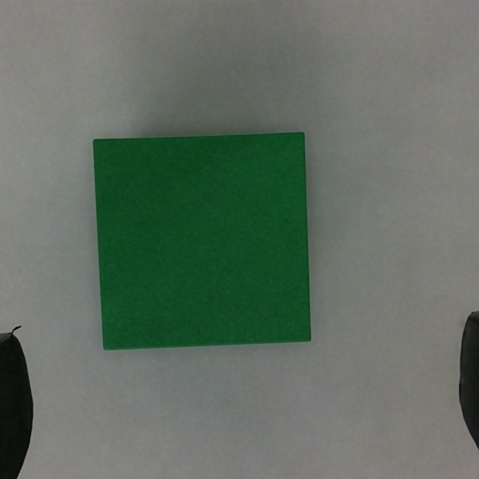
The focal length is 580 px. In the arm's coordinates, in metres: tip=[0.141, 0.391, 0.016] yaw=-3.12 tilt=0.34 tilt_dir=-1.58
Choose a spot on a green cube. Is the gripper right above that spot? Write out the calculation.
Green cube: at (216, 225)
Where the gripper would land: (240, 341)
Error right in the image ~ -0.004 m
Error up in the image ~ 0.027 m
Image right, in the arm's axes = (cos(yaw), sin(yaw)) = (cos(-3.12), sin(-3.12)) = (-1.000, -0.022)
Image up, in the arm's axes = (-sin(yaw), cos(yaw)) = (0.022, -1.000)
Move = error right * image right + error up * image up = -0.004 * (-1.000, -0.022) + 0.027 * (0.022, -1.000) = (0.005, -0.027) m
Goal = tip + move = (0.141, 0.391) + (0.005, -0.027) = (0.146, 0.364) m
Length of the move = sqrt(0.005**2 + (-0.027)**2) = 0.027 m
Lined up (within 0.02 m)? 0.027 >= 0.02, so no
